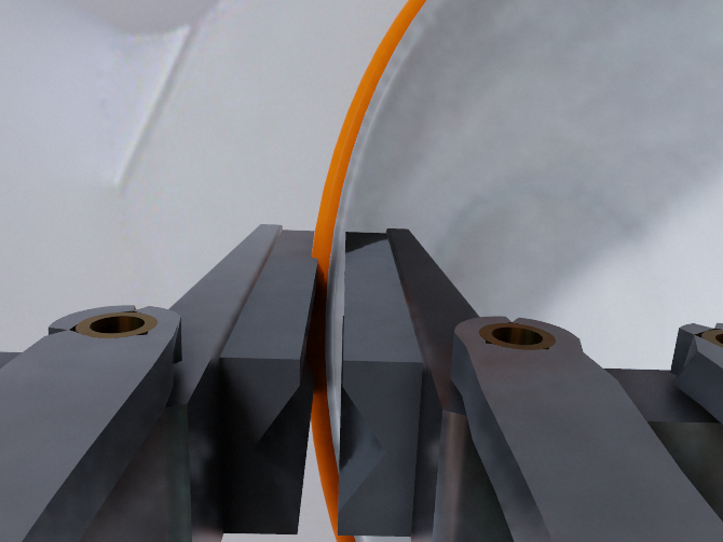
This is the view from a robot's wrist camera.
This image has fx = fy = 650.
- What depth would a depth sensor at the camera report for pixel (x=371, y=427)?
A) 4.4 cm
B) 6.3 cm
- B)
- Distance of pixel (x=543, y=168) from the lens?
A) 7.0 cm
B) 19.9 cm
C) 11.8 cm
- B)
- Determine whether pixel (x=696, y=304) is located at a distance greater than 50 cm from the camera.
A) Yes
B) No
- B)
- What depth would a depth sensor at the camera report for pixel (x=605, y=183)?
A) 20.7 cm
B) 12.1 cm
- A)
- Estimate how far from the lens pixel (x=384, y=279) is.
A) 8.9 cm
B) 15.7 cm
C) 5.0 cm
D) 27.7 cm
- A)
- What's the camera's distance to pixel (x=230, y=315)?
A) 7.0 cm
B) 3.7 cm
- A)
